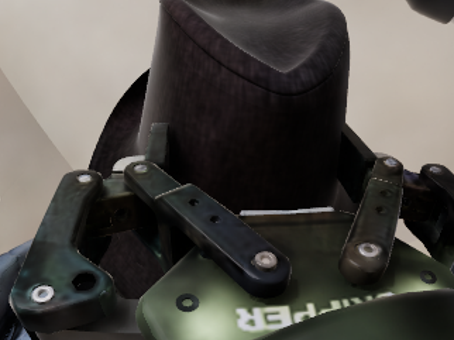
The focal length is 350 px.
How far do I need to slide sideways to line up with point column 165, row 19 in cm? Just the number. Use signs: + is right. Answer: -4.0
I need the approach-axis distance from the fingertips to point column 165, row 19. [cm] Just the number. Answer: 1.9
